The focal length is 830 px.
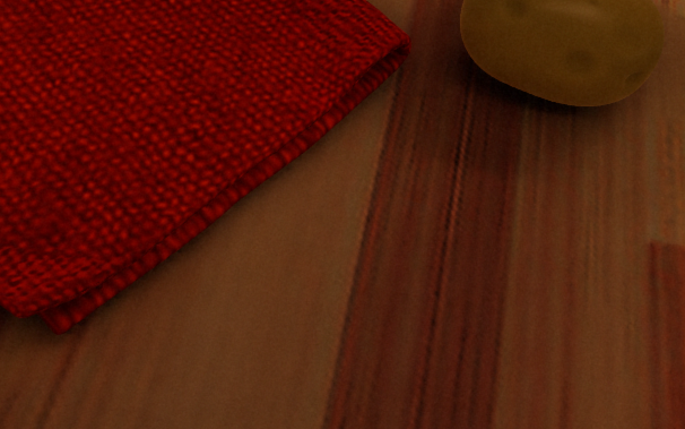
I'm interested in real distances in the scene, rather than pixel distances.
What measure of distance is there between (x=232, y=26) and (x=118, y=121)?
3.5cm

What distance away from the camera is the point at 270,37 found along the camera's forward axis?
0.603ft

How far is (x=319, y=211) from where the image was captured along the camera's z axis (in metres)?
0.169

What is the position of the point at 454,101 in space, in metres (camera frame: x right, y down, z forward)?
(0.026, -0.026, 0.189)

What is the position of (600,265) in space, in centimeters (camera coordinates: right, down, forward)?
(5.3, 1.1, 17.0)

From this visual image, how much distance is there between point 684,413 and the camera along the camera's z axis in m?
0.155

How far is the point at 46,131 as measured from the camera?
0.164m

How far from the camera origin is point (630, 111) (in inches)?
7.62

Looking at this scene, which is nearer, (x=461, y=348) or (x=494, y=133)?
(x=461, y=348)

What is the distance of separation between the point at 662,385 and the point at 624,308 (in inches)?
0.65

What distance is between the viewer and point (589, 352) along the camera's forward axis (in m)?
0.159

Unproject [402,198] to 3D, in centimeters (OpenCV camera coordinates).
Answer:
(1.3, -0.3, 17.3)

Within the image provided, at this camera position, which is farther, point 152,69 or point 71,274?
point 152,69

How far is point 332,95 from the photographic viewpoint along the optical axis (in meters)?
0.176

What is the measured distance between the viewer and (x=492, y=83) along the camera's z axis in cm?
19.3

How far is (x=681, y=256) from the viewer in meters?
0.173

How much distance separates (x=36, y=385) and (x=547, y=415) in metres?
0.090

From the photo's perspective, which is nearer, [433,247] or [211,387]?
[211,387]

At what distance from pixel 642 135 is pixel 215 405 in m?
0.114

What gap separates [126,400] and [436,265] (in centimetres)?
6.4

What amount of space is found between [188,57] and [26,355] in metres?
0.069
